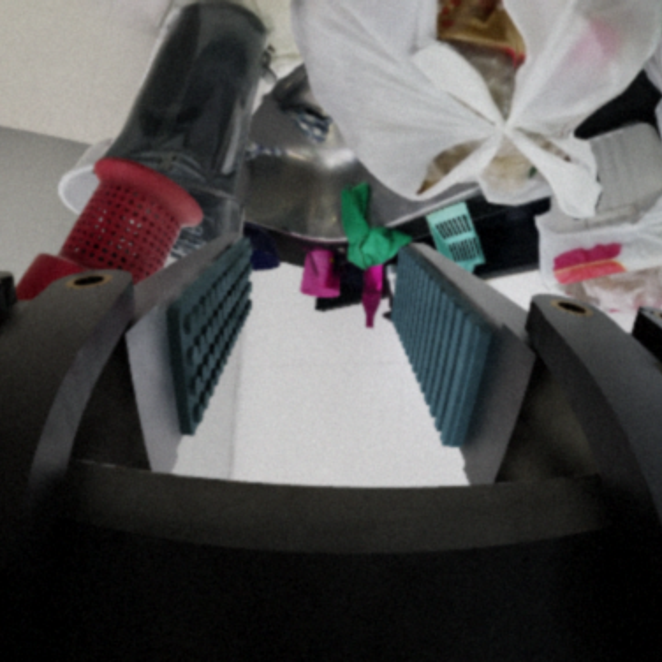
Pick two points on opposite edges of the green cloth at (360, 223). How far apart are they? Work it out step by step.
Actual size ≈ 16.1 cm
Opposite edges: (341, 198), (389, 259)
Size in pixels = √((389 − 341)² + (259 − 198)²) = 78 px
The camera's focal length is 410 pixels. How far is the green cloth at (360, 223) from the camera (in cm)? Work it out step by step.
Distance from the camera = focal length × actual size ÷ size in pixels = 410 × 16.1 ÷ 78 = 84.6 cm
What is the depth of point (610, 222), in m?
0.366
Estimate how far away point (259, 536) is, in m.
0.021
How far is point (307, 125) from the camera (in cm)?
73.9
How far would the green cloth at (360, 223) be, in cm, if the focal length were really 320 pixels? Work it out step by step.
Distance from the camera = focal length × actual size ÷ size in pixels = 320 × 16.1 ÷ 78 = 66.1 cm
